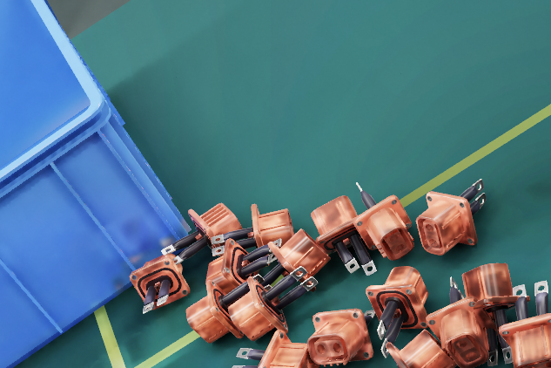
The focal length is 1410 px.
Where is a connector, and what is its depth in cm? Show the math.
Position in the image: (208, 226)
Edges: (189, 209), (204, 246)
Size in the image = √((204 − 189)² + (246 − 209)²) = 40 px
Real size ≈ 3.4 cm
Depth = focal length × real size / size in the image = 1410 × 3.4 / 40 = 119.8 cm
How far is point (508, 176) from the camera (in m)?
1.066
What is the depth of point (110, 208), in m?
1.152
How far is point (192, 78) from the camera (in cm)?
138.7
